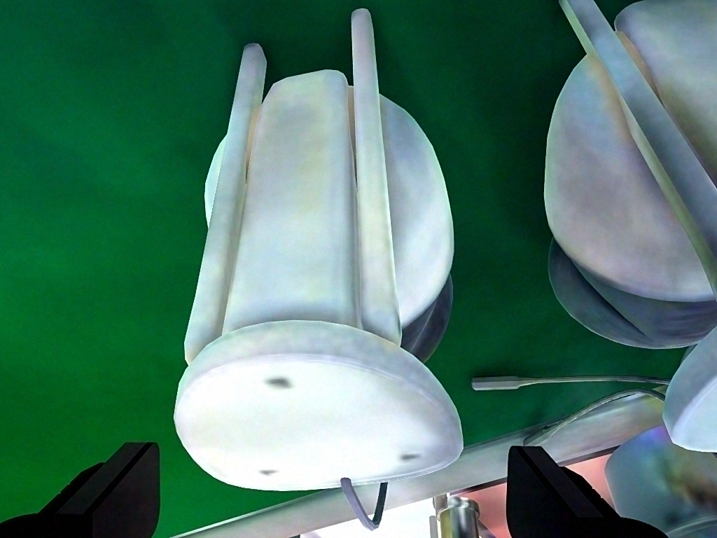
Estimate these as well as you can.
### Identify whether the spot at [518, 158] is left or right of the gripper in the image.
right

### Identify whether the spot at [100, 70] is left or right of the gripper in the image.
left

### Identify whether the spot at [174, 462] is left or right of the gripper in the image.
left

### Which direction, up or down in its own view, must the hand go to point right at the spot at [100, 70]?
up

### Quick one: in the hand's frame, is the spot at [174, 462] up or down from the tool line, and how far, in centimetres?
11.0 down

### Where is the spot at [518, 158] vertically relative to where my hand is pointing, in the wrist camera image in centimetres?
9.2 up

